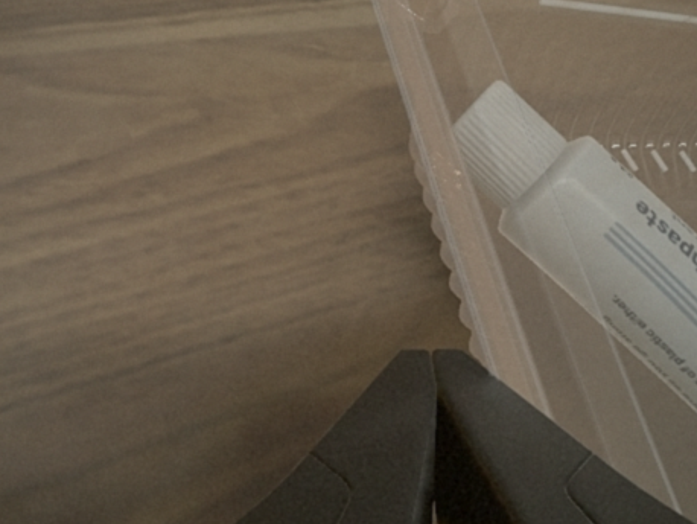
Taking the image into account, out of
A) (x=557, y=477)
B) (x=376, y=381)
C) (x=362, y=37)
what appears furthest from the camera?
(x=362, y=37)

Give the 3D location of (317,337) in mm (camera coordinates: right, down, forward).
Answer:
(-6, 16, 169)

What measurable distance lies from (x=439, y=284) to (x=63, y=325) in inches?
3.20

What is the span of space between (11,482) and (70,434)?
0.46 inches

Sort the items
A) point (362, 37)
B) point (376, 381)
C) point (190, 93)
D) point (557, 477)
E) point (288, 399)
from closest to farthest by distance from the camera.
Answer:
point (557, 477) → point (376, 381) → point (288, 399) → point (190, 93) → point (362, 37)

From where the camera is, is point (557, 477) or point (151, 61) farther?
point (151, 61)

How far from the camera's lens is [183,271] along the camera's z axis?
16.6 cm

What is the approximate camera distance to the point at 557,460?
72 mm

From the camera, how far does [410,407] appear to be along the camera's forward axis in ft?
0.279

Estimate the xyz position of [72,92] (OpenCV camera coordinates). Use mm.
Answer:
(-61, -37, 178)

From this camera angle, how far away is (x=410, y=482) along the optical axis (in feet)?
0.225

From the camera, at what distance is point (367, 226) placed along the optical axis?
186 mm

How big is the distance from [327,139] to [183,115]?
0.035 meters

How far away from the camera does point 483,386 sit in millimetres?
91

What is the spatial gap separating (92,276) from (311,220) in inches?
1.93

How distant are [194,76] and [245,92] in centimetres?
1.3

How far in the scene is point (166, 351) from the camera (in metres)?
0.157

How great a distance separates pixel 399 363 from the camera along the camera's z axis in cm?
9.9

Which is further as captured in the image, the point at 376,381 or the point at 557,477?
the point at 376,381

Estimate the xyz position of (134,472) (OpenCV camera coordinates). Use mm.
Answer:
(-38, 37, 145)

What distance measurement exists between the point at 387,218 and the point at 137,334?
6.4cm

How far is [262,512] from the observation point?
2.52 inches

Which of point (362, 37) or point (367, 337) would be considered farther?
point (362, 37)
